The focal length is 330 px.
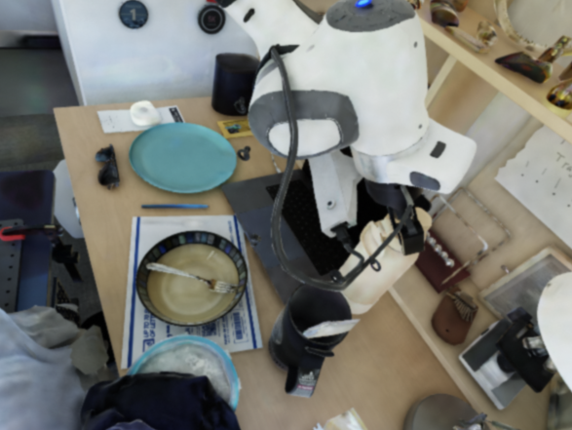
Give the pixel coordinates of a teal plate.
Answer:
[163, 159]

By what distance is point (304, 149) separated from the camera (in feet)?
1.09

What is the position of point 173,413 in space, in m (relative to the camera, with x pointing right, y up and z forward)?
(-0.143, -0.254, 0.435)

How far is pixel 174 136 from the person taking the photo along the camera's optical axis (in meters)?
0.93

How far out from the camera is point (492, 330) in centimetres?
71.8

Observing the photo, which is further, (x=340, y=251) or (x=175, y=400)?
(x=340, y=251)

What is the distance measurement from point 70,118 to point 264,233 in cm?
60.3

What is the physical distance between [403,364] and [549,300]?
434mm

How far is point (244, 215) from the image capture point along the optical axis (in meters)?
0.80

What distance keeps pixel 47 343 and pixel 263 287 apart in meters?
0.37

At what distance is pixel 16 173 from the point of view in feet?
2.54

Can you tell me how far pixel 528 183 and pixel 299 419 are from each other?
0.64 m

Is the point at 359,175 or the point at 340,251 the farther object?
the point at 340,251

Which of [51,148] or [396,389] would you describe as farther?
[51,148]

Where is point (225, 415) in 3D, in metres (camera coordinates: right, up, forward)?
(-0.085, -0.282, 0.478)

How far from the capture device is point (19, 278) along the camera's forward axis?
0.64 metres

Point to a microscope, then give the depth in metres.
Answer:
(514, 357), 0.601 metres

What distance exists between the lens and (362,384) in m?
0.64

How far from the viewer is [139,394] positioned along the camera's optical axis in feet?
1.45
